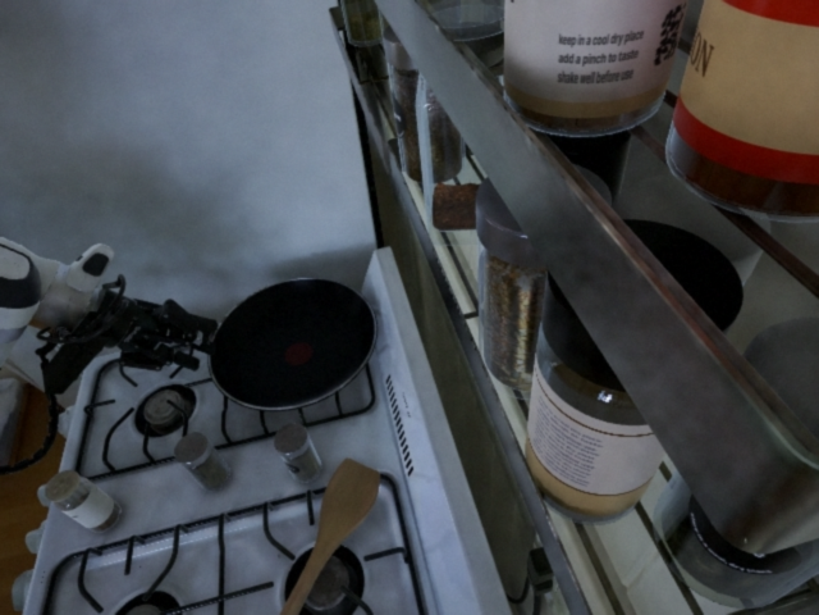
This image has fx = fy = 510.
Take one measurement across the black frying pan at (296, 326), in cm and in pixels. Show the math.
Real span ≈ 26.9 cm
Edges: (210, 375), (374, 314)
Span in pixels = √((374 − 210)² + (375 − 314)²) = 175 px
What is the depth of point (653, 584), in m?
0.307
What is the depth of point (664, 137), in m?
0.197
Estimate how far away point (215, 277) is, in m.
0.958
